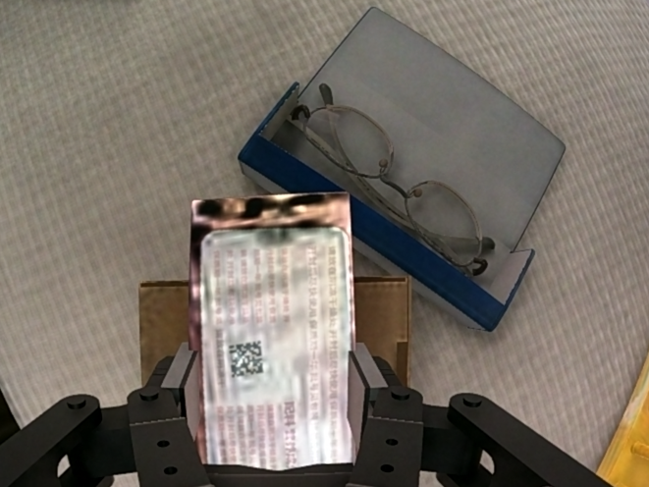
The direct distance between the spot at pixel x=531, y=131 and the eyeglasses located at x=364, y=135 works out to 11.4 centimetres.
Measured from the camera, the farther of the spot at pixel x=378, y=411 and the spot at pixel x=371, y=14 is the spot at pixel x=371, y=14.
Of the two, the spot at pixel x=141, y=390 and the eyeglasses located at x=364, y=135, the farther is the eyeglasses located at x=364, y=135.
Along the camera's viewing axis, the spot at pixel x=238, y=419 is 13.8 centimetres out.
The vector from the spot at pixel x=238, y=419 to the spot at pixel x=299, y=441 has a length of 2.2 centimetres.
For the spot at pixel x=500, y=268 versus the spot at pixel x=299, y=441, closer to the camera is the spot at pixel x=299, y=441.
